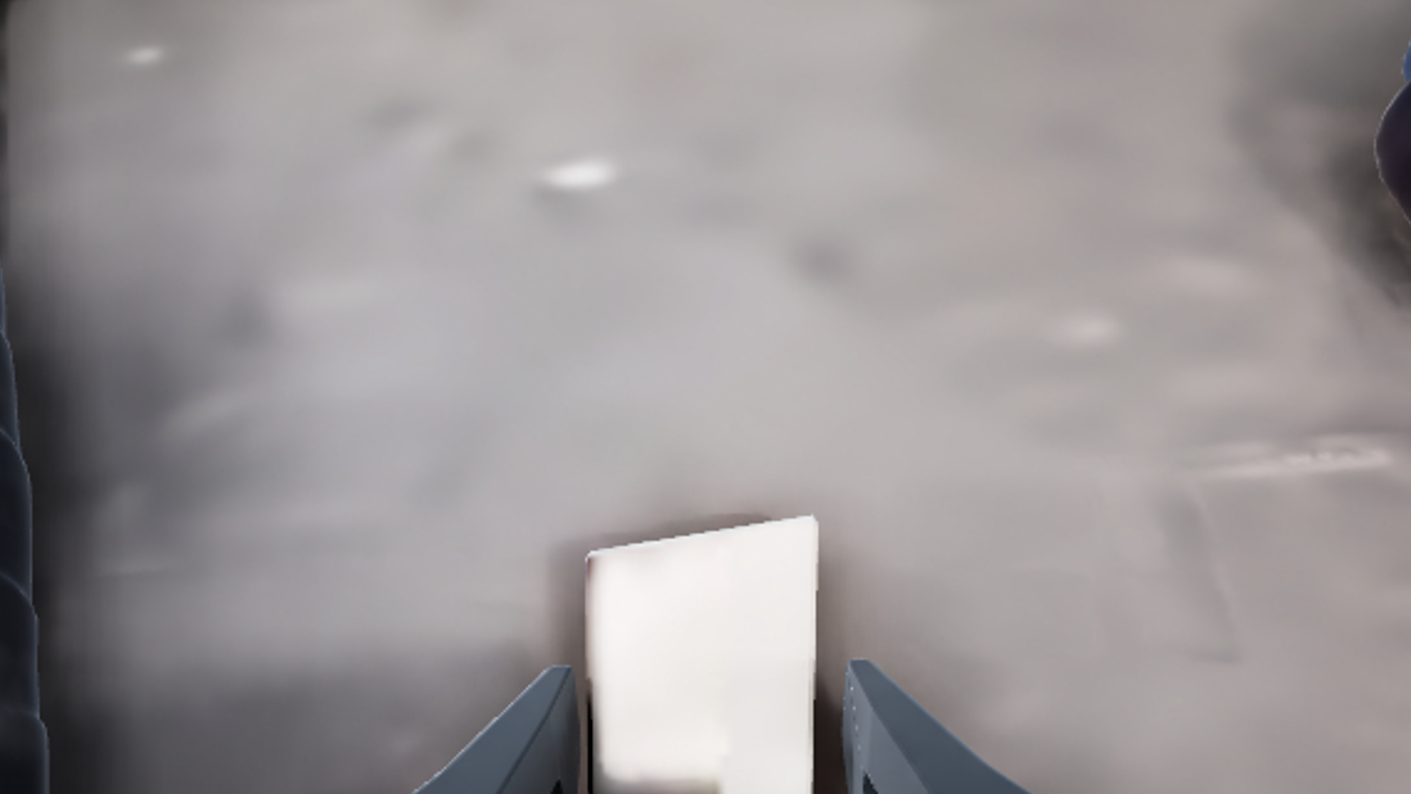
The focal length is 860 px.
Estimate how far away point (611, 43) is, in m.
0.167
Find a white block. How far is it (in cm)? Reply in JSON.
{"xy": [665, 745], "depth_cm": 11.0}
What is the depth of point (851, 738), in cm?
11.1
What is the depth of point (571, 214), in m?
0.153
